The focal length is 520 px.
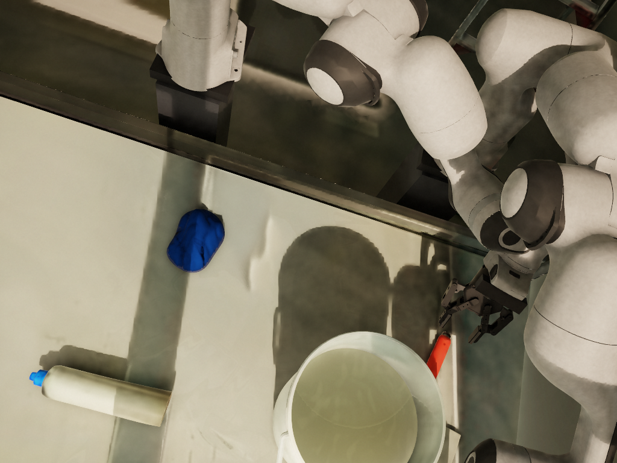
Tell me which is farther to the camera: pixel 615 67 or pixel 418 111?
pixel 615 67

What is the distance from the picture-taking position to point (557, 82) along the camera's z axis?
29.14 inches

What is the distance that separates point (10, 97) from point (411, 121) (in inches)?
35.83

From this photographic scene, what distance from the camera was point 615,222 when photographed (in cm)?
64.9

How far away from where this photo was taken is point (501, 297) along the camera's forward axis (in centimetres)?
94.5

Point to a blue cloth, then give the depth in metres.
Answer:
[202, 228], 1.074 metres

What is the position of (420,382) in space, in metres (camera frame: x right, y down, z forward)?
(0.186, 0.251, 0.870)

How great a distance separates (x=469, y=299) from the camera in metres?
1.034

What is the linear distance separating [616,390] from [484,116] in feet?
1.323

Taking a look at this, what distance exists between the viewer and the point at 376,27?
72.4cm

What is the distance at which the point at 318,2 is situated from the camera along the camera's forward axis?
2.311 feet

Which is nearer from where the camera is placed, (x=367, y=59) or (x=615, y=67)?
(x=367, y=59)

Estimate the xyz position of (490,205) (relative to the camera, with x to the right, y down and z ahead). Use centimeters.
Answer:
(31.2, -4.5, 89.5)

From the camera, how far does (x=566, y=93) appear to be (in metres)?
0.711

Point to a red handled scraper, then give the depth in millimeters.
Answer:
[445,344], 1123 millimeters

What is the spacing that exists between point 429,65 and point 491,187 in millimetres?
318

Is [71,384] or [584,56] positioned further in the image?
[71,384]

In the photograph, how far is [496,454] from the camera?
2.365 feet

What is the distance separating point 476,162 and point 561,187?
0.306 metres

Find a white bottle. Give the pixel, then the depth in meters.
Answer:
(120, 403), 0.918 meters
